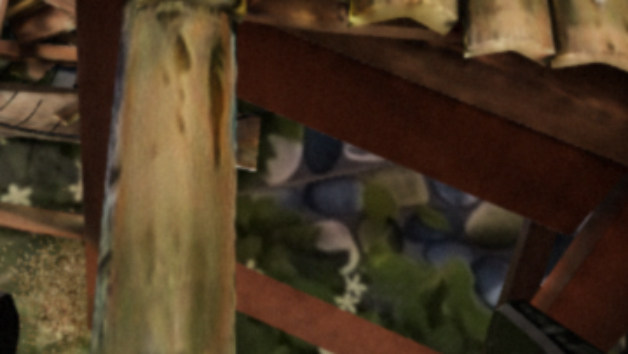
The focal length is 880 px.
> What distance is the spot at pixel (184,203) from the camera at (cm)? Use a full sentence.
Relative to the camera, the spot at pixel (184,203) sits at a depth of 20.9 centimetres.
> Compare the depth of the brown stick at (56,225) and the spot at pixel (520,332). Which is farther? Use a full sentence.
Of the brown stick at (56,225) and the spot at pixel (520,332), the one sitting further away is the brown stick at (56,225).
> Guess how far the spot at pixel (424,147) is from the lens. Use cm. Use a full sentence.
From where the picture was taken, the spot at pixel (424,147) is about 31.0 centimetres away.
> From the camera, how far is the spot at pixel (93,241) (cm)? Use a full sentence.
The camera sees the spot at pixel (93,241) at a depth of 46.6 centimetres.
